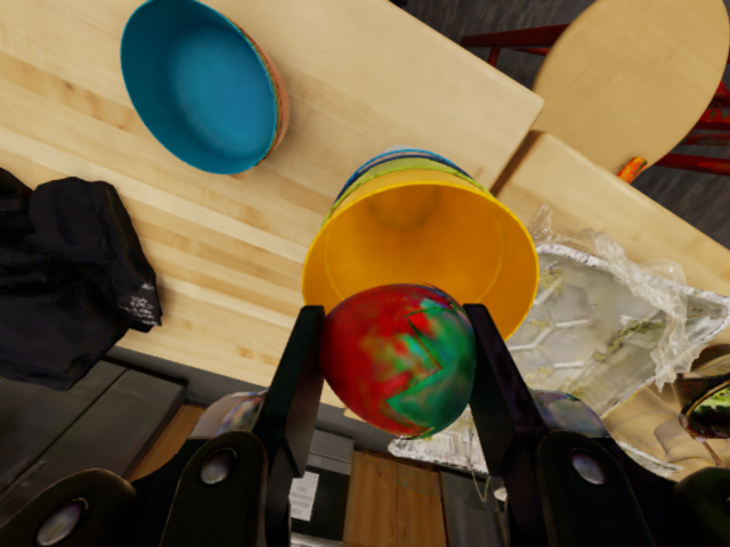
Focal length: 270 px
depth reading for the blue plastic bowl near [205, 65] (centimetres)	25.0
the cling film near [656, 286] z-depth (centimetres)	26.5
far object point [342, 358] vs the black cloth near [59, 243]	black cloth near [59, 243]
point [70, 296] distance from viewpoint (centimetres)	34.0
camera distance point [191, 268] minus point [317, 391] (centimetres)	32.5
